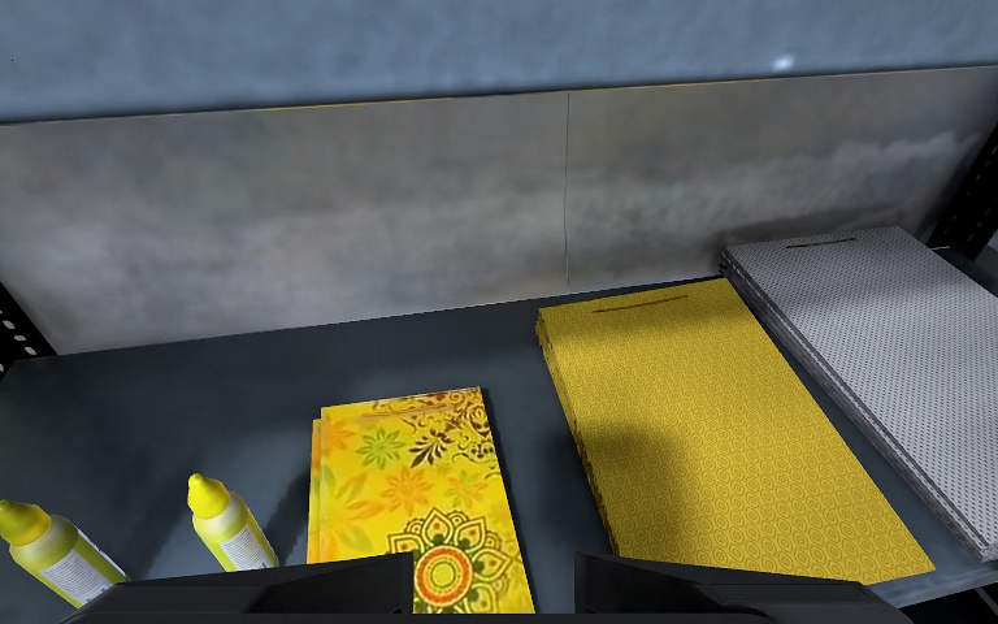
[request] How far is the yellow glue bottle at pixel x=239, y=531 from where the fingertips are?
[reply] Around 26.2 centimetres, I'd say.
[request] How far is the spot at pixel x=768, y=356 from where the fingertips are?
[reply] Around 44.3 centimetres, I'd say.
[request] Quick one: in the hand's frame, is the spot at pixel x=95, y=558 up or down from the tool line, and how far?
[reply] For the arm to point straight at the spot at pixel x=95, y=558, its up/down shift in the gripper's frame is 8.9 centimetres down.
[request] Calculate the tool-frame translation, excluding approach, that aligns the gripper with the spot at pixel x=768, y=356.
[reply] To line the gripper up with the spot at pixel x=768, y=356 in its own frame, it should move 25.5 centimetres to the right and 2.9 centimetres up.
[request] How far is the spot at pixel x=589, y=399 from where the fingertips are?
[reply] Around 34.8 centimetres, I'd say.
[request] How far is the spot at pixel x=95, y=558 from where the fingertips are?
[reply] Around 34.1 centimetres, I'd say.
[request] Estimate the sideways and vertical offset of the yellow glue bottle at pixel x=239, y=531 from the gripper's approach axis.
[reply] Go 15.9 centimetres to the left and 6.8 centimetres down.
